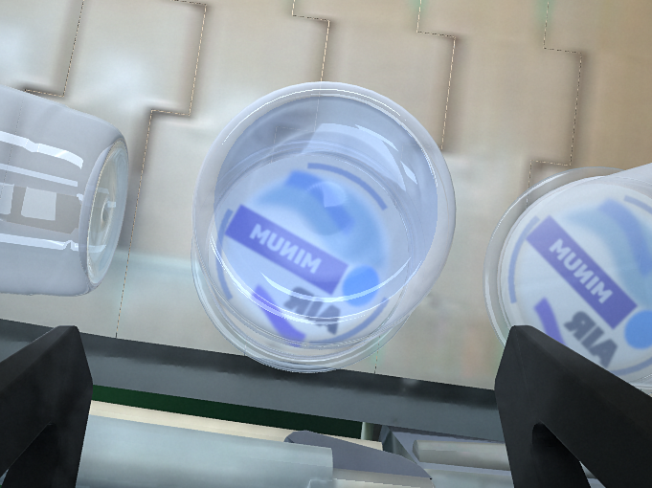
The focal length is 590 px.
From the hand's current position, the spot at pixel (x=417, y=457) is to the right.
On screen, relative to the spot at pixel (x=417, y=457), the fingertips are higher.
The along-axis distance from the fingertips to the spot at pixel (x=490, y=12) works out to 12.1 cm.
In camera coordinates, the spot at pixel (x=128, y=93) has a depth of 17.7 cm.
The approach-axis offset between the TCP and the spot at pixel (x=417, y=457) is 2.4 cm.
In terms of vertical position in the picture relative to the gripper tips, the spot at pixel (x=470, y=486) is further down.
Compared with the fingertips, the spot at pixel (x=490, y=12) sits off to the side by 6.1 cm to the right.
